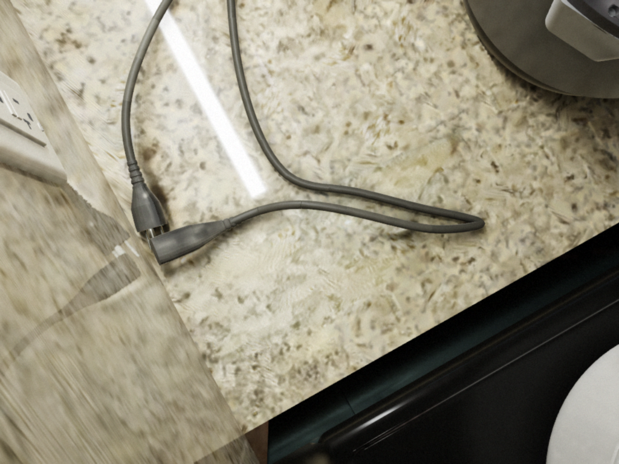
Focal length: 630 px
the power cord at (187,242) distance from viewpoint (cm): 50
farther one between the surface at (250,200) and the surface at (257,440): surface at (257,440)
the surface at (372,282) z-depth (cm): 53
